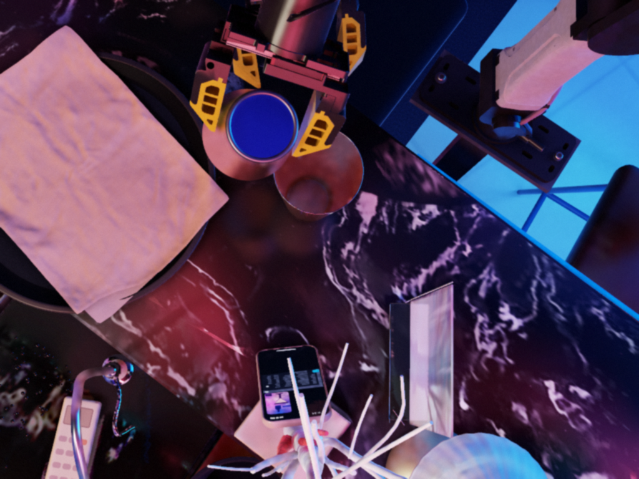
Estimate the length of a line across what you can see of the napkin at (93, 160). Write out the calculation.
Real size: about 22.4 cm
Endpoints: (10, 237), (148, 110)
Size in the image = sqrt((148 - 10)^2 + (237 - 110)^2) = 188 px
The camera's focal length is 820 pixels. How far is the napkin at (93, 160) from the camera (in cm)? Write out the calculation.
Depth = focal length * real size / size in the image = 820 * 22.4 / 188 = 97.7 cm
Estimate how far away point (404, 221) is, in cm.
102.7
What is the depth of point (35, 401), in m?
1.05
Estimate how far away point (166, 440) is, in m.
1.05
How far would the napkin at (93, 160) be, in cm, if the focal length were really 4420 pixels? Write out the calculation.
Depth = focal length * real size / size in the image = 4420 * 22.4 / 188 = 526.6 cm
